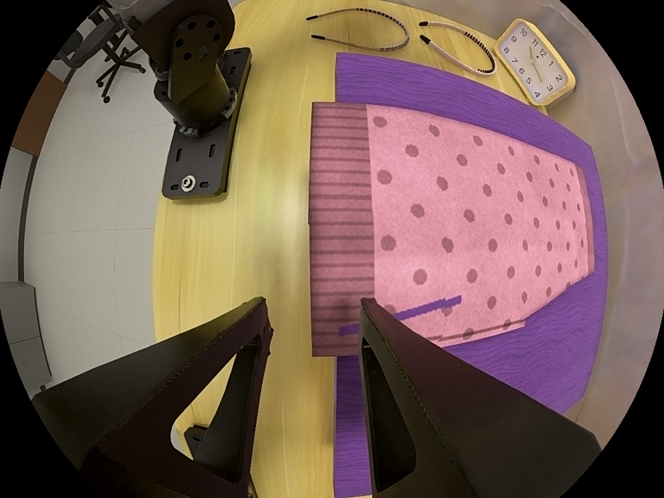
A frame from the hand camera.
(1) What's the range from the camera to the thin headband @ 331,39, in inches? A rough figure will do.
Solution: 9 in
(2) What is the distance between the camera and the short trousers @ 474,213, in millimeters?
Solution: 121 mm
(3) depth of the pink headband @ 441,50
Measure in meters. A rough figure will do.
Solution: 0.23 m
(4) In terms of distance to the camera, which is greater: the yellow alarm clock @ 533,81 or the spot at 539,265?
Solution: the yellow alarm clock @ 533,81
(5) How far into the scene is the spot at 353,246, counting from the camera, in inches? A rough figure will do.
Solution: 5 in
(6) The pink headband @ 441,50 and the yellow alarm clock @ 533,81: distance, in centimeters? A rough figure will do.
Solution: 19 cm
